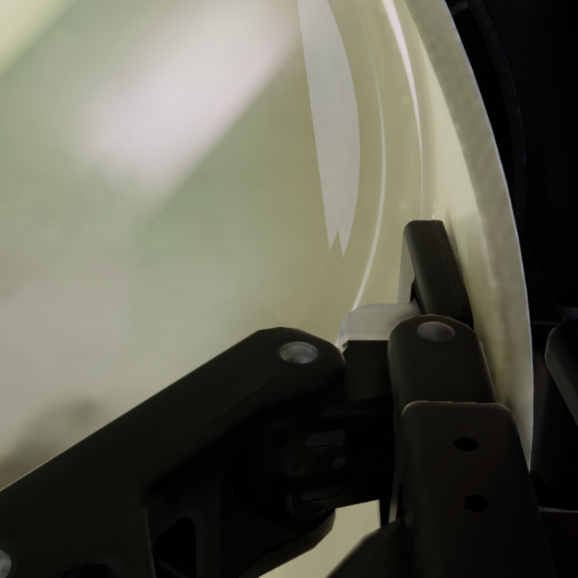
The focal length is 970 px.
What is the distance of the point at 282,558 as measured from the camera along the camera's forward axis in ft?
0.407

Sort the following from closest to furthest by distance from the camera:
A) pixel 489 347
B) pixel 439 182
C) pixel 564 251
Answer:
pixel 489 347 < pixel 439 182 < pixel 564 251

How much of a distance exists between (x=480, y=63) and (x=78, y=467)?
0.160 meters

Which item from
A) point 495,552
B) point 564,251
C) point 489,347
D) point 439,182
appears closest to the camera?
point 495,552

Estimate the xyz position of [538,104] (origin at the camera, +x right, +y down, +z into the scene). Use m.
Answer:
(0.060, -0.045, 0.233)

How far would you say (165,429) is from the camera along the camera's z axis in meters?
0.105

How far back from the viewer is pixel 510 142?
0.235 meters

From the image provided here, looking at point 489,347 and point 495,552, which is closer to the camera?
point 495,552

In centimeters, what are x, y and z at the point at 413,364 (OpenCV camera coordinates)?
(1.5, 0.9, 11.8)

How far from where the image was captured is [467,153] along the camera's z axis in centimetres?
9.5

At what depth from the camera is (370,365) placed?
0.422 ft

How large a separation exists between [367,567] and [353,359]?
0.042 meters

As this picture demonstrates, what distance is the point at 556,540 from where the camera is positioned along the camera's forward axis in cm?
9.5

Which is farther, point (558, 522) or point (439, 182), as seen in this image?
point (439, 182)

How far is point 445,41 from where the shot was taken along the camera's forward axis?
0.090 m

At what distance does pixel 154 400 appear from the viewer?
0.110m

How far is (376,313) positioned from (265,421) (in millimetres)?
35

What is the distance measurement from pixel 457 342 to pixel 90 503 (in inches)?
2.05

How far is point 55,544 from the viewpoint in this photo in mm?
89

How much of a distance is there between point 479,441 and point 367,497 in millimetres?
33

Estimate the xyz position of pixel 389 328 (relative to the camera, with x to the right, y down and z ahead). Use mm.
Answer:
(14, 6, 138)

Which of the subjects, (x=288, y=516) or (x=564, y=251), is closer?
(x=288, y=516)

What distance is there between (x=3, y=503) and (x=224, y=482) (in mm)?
35
